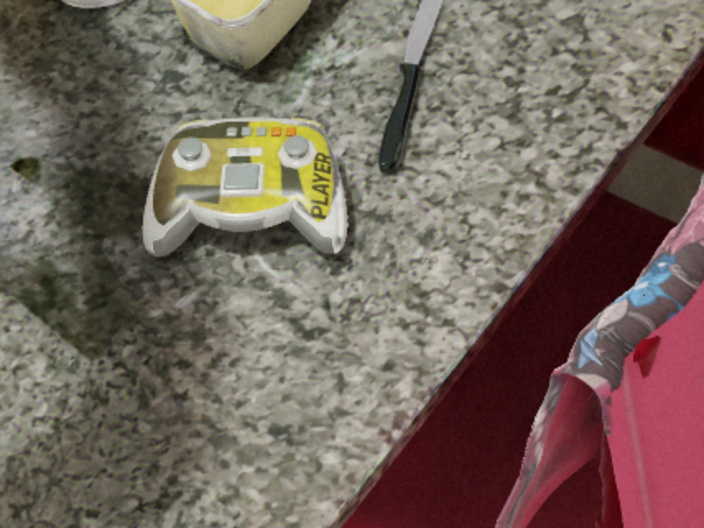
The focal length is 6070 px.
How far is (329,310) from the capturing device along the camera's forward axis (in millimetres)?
4390

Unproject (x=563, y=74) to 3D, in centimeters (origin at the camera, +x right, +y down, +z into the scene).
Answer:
(15.6, -14.0, 448.1)

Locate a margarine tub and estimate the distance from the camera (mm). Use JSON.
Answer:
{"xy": [239, 7], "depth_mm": 4476}

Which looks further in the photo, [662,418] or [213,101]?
[213,101]

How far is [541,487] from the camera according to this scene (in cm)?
435.5

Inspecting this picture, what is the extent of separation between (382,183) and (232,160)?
11.3cm

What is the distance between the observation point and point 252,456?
432.8 cm

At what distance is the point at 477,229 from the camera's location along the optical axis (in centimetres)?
441.4

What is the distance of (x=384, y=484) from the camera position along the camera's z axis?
15.131ft

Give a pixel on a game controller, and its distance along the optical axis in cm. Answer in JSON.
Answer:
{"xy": [191, 186], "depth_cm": 440.7}

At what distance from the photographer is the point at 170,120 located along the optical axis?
449.7 centimetres

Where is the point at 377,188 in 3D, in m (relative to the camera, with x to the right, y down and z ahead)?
(0.019, -0.055, 4.444)

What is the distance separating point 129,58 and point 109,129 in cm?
6.5

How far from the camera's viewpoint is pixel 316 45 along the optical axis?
452.0cm

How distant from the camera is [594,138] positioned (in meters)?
4.447

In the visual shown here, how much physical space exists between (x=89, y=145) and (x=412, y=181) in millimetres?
245

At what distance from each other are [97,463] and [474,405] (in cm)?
41.0
